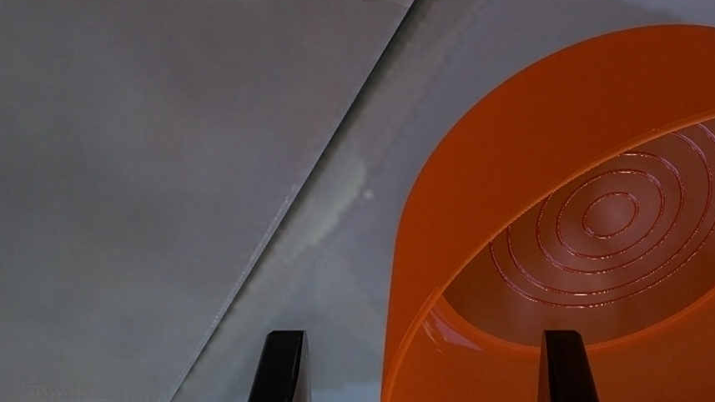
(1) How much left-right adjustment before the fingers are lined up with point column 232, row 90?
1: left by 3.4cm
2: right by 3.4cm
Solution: 1
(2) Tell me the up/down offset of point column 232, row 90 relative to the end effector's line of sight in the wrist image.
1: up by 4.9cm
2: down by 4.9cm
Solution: 1
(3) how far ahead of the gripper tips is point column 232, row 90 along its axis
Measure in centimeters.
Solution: 1.5cm
